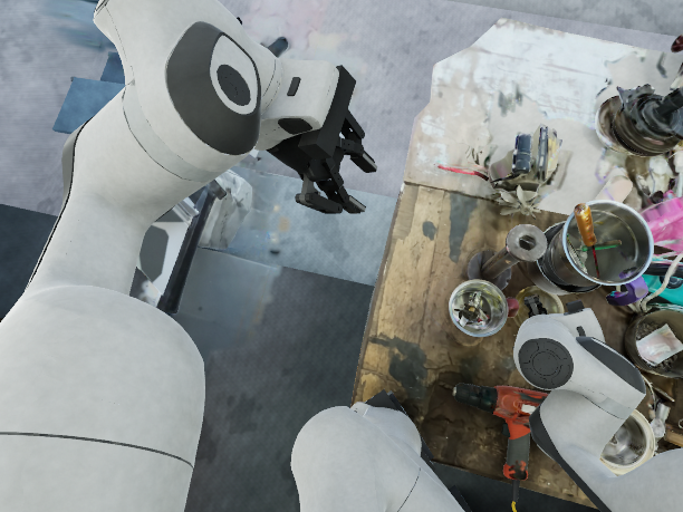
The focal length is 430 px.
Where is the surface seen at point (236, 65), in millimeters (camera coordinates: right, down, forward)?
(-81, -149, 342)

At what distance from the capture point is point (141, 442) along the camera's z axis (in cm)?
18.1

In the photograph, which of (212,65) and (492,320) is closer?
(212,65)

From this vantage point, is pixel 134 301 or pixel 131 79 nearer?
pixel 134 301

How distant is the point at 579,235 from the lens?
801 millimetres

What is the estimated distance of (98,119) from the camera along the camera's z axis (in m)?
0.349

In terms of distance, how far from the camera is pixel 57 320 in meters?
0.194

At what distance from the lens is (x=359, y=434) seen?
18.44 inches

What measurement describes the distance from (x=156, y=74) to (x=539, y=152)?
2.482ft

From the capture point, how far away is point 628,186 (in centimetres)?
93.8

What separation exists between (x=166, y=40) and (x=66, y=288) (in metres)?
0.200

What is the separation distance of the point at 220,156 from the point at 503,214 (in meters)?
0.758

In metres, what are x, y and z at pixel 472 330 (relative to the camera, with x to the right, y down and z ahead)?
(0.278, 0.157, 0.889)

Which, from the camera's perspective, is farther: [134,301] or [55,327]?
[134,301]

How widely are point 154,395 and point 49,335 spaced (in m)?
0.050

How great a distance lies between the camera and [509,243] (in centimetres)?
70.0

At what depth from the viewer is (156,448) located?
18.6 cm
